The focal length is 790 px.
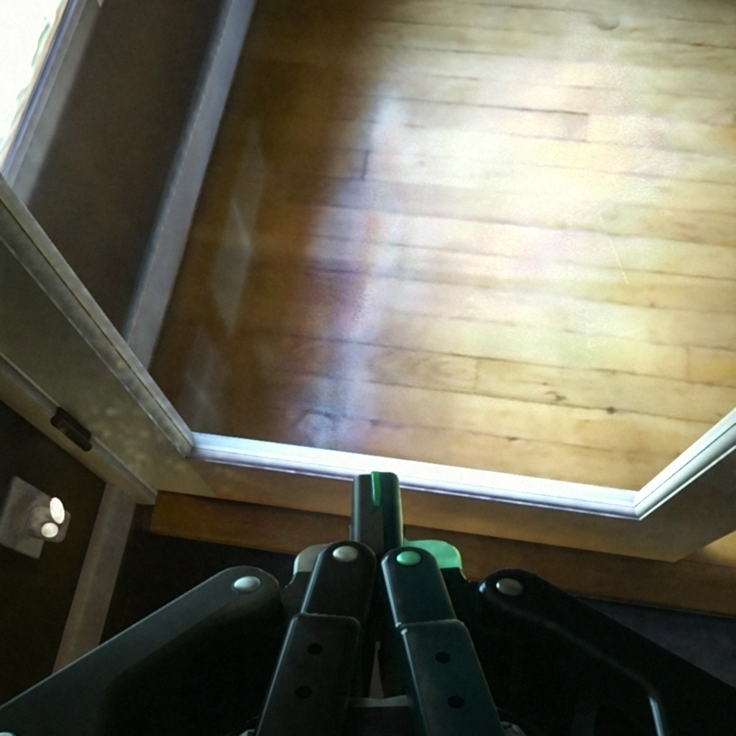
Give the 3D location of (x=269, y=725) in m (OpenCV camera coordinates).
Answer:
(-0.014, 0.050, 0.110)

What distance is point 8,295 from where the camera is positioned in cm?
60.3

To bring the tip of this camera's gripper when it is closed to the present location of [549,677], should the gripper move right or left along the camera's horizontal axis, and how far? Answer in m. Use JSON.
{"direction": "right", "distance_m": 0.032}

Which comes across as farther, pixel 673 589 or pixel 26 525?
pixel 673 589

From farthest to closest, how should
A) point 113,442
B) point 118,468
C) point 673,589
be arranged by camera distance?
point 673,589, point 118,468, point 113,442

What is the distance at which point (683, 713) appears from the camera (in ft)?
0.388

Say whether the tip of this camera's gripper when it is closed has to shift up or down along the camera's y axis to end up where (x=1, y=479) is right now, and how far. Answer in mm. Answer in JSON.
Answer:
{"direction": "down", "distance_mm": 84}

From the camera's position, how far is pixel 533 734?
119 mm

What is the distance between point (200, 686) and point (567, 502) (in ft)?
2.744

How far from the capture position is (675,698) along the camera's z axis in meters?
0.121

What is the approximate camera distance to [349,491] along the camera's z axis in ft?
3.328

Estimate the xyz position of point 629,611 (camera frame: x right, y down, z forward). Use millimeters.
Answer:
(374, 347, 1133)

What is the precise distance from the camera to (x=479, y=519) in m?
1.048

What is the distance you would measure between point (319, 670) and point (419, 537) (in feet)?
3.461

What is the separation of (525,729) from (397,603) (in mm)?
30

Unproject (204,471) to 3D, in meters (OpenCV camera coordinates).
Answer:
(-0.212, 0.135, 1.029)

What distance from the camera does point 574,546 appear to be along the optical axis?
111.3cm

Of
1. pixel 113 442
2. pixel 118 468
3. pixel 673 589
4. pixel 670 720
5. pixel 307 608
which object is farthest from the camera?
pixel 673 589

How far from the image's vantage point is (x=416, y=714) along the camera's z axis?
0.375ft

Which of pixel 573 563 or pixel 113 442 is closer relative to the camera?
pixel 113 442

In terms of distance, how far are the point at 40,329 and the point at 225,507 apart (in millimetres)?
577

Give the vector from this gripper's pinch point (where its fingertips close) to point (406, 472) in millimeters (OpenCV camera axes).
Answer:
(44, 91, 753)

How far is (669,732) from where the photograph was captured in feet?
0.376

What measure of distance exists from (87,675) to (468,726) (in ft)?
0.199

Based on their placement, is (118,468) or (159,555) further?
(159,555)

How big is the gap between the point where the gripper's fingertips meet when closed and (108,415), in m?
0.717

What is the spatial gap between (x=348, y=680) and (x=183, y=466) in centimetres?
93.3
